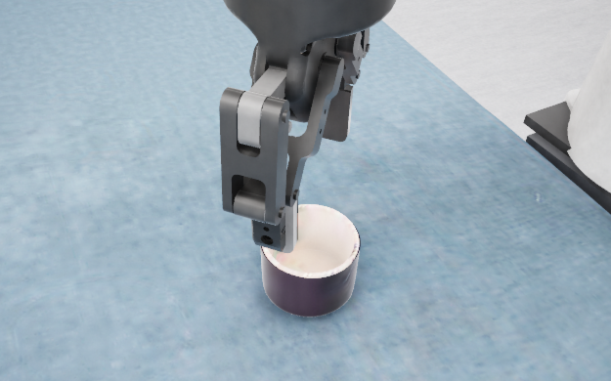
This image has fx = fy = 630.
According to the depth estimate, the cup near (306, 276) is 0.346 m from the camera.
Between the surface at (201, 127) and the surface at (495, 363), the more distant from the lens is the surface at (201, 127).
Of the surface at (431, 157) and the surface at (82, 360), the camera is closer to the surface at (82, 360).
